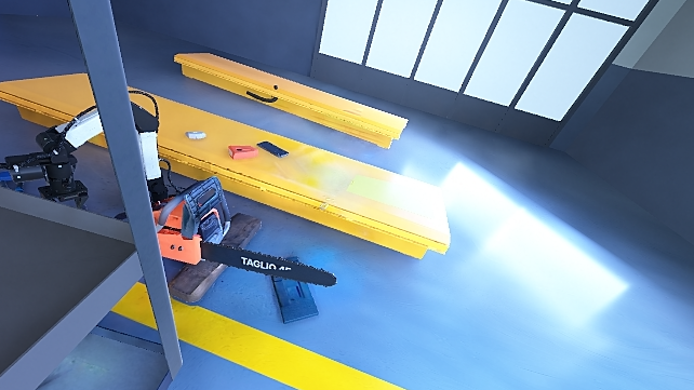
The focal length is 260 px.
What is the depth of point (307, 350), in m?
0.79
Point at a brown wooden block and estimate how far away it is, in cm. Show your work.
Location: (184, 285)
Endpoints: (182, 267), (208, 288)
Size in pixels = √((208 − 182)² + (288 − 267)²) = 33 px
Actual size ≈ 11.5 cm
Depth = focal length × actual size ÷ size in pixels = 260 × 11.5 ÷ 33 = 90.6 cm
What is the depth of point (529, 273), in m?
1.32
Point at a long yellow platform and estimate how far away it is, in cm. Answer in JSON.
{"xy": [409, 201], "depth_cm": 125.8}
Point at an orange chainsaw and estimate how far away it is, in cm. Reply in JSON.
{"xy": [205, 237], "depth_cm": 86.9}
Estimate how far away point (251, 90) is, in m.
2.48
